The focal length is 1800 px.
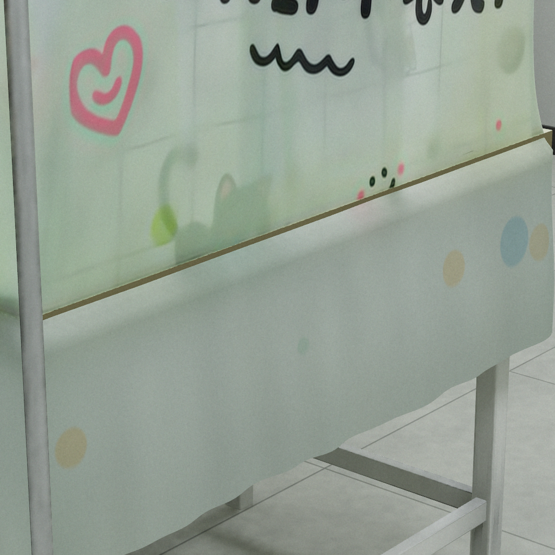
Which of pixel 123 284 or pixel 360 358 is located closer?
pixel 123 284

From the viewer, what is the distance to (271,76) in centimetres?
203.4

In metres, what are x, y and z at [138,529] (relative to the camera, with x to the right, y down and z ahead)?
(-0.153, 0.278, 1.986)

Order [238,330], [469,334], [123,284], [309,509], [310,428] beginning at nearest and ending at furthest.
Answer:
[123,284], [238,330], [310,428], [469,334], [309,509]

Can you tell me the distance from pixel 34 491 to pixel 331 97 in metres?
0.63

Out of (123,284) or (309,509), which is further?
(309,509)

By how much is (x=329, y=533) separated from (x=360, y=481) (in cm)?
20.9

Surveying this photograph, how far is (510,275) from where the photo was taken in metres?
2.50

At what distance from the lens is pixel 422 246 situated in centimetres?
232.2

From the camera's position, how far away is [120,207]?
1887 millimetres

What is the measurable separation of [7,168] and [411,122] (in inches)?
25.66

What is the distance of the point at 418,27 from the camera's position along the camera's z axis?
7.336 ft

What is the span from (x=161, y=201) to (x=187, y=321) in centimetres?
14.3

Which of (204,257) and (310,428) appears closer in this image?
(204,257)

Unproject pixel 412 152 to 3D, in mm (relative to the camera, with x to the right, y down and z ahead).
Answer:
(171, -158, 2285)

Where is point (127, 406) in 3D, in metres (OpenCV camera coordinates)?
(-0.161, 0.139, 1.941)

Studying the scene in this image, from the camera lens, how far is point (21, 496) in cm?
188.0

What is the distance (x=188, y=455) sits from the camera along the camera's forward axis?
2.03 meters

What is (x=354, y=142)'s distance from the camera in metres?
2.18

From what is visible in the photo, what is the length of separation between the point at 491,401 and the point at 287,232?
653mm

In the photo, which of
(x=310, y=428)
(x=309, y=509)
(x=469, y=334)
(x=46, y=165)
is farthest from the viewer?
(x=309, y=509)

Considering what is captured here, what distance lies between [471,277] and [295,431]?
384 mm

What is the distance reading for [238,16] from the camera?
77.37 inches
